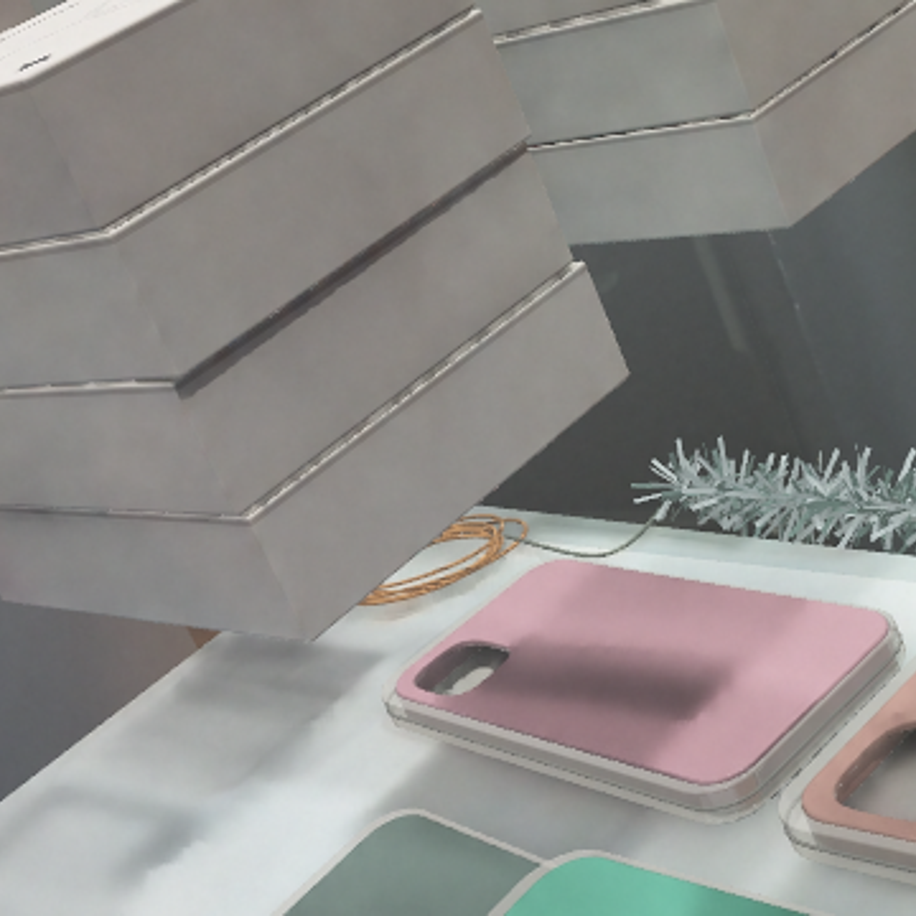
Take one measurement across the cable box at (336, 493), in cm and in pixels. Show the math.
True size ≈ 9.1 cm
Endpoints: (43, 607), (620, 383)
Size in pixels = sqrt((620 - 43)^2 + (607 - 383)^2) = 619 px
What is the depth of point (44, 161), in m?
0.21
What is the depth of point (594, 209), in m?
0.33
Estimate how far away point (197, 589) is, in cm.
24.1
